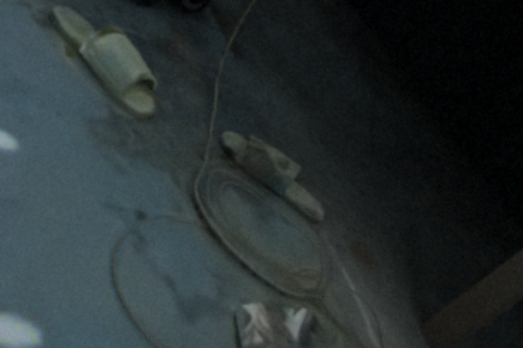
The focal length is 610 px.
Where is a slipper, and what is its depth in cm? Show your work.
Location: (114, 58)
Opposite edges: (90, 72), (129, 41)
Apparent size = √((129 - 90)² + (72 - 41)²) = 50 px
Real size ≈ 9.2 cm
Distance from the camera = focal length · real size / apparent size = 610 · 9.2 / 50 = 112.2 cm
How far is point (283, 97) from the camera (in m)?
1.62
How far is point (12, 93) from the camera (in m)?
0.90
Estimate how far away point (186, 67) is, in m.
1.36
